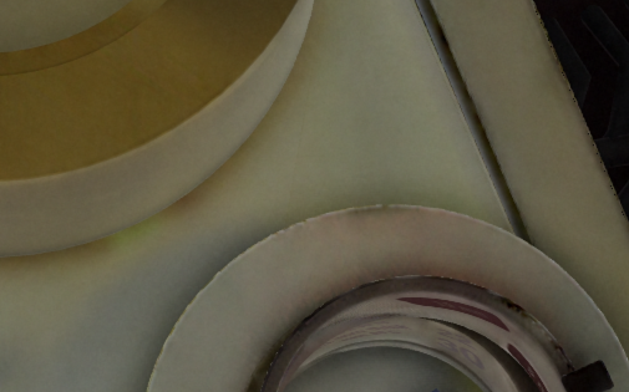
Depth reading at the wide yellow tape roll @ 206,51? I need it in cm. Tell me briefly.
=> Roughly 48.1 cm from the viewpoint.
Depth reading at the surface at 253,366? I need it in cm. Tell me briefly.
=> Roughly 49.7 cm from the viewpoint.
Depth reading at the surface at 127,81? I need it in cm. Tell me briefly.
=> Roughly 47.9 cm from the viewpoint.
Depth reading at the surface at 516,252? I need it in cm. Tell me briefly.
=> Roughly 50.2 cm from the viewpoint.
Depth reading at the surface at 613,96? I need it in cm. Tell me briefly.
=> Roughly 80.2 cm from the viewpoint.
